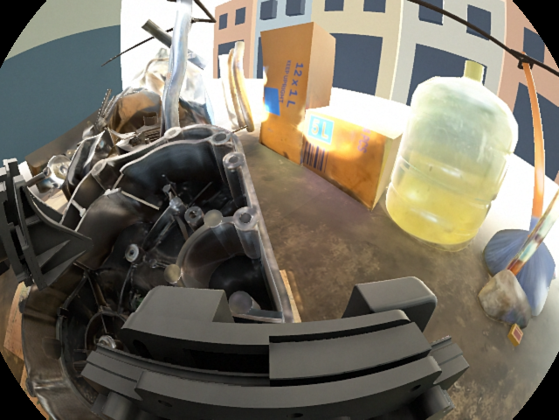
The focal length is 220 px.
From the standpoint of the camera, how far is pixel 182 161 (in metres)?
0.233

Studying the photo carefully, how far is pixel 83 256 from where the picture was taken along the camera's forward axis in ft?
0.553

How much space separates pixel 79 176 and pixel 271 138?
0.756 metres

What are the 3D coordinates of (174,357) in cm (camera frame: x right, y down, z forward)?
(-2.1, 2.9, 3.2)

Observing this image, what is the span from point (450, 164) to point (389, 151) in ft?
0.537

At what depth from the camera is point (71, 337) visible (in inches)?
5.88

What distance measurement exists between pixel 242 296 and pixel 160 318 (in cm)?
10.4

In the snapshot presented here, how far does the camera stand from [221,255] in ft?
0.664

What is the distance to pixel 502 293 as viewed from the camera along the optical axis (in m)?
0.266

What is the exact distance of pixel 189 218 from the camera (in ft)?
0.648

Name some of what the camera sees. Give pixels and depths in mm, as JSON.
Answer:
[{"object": "low orange carton", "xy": [348, 140], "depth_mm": 581}, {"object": "blue-grey metal tube", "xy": [177, 42], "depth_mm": 456}, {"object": "stone", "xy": [500, 298], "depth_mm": 267}, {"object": "orange cardboard box", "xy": [300, 60], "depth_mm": 617}, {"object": "yellow plastic jug", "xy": [460, 151], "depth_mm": 333}, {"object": "loose stick", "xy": [513, 267], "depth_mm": 266}]

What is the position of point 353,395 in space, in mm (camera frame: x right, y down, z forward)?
(10, 25, 21)

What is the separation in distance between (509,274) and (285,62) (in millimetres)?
941

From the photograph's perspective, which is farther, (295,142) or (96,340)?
(295,142)

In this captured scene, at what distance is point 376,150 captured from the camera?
517 mm

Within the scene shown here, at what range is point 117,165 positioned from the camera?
0.691 ft

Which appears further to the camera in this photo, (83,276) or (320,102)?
(320,102)

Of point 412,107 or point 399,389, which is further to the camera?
point 412,107
